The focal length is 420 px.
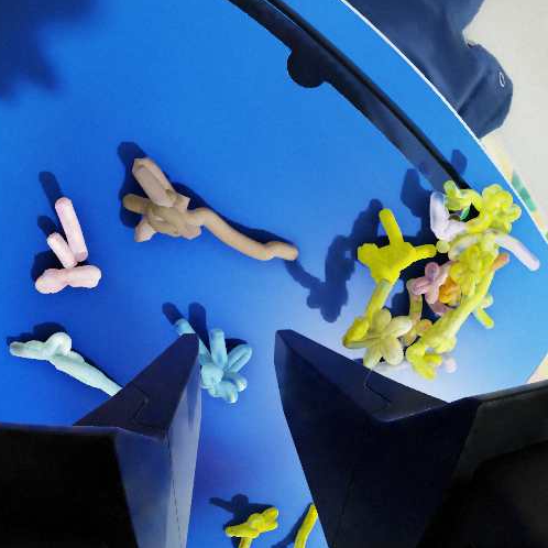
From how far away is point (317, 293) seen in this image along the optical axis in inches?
9.28

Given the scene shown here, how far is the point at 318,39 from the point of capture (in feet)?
0.67

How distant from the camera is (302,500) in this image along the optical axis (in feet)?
0.92

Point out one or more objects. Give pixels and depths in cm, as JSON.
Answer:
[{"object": "brown pipe cleaner flower", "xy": [170, 211], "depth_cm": 18.1}, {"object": "pale pink flower", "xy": [50, 277], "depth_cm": 18.5}, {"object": "light blue flower", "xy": [219, 374], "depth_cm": 21.2}, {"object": "yellow pipe cleaner flower", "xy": [390, 266], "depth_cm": 21.8}]

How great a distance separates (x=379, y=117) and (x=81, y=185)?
0.34 meters

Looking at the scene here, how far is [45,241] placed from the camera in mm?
191

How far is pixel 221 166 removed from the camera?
0.20 metres

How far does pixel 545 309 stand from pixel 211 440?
0.906ft

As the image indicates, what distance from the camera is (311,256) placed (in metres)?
0.23

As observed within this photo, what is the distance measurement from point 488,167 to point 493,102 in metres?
0.35

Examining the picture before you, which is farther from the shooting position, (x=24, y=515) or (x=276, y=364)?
(x=276, y=364)

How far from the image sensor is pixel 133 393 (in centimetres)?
6.5

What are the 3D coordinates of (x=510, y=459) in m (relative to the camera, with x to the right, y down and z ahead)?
(0.029, 0.021, 0.040)

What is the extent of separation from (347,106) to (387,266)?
89mm

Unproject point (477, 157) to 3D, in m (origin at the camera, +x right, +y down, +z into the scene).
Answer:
(0.132, -0.073, 0.239)

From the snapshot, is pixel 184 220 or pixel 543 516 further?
pixel 184 220

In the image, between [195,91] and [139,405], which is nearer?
[139,405]

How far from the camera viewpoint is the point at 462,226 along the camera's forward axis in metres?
0.23
